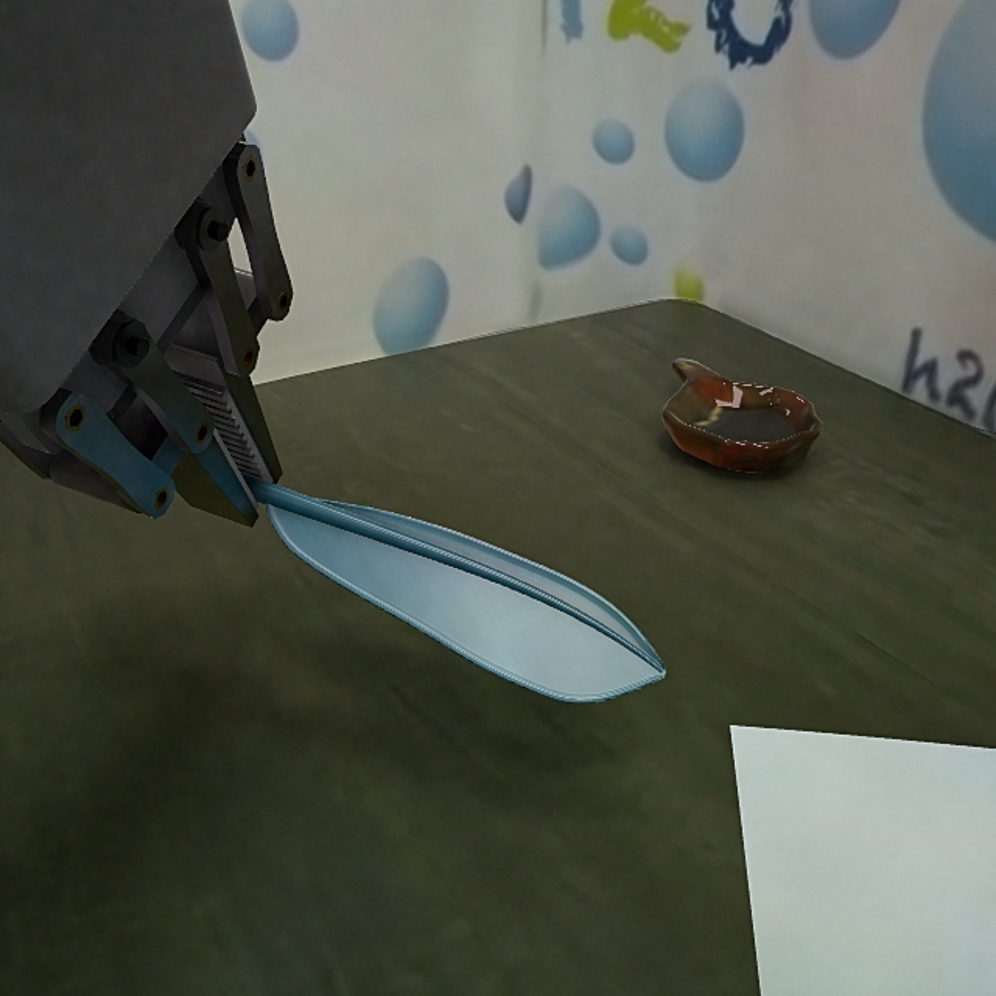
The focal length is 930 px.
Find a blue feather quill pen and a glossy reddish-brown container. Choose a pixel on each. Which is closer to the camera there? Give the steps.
Blue feather quill pen: at (466, 576), depth ~ 28.2 cm
Glossy reddish-brown container: at (733, 417), depth ~ 47.4 cm
Comparison: 28.2 < 47.4
Closer: blue feather quill pen
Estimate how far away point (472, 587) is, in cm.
28.1
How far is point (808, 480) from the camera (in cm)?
44.7
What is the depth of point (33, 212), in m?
0.16
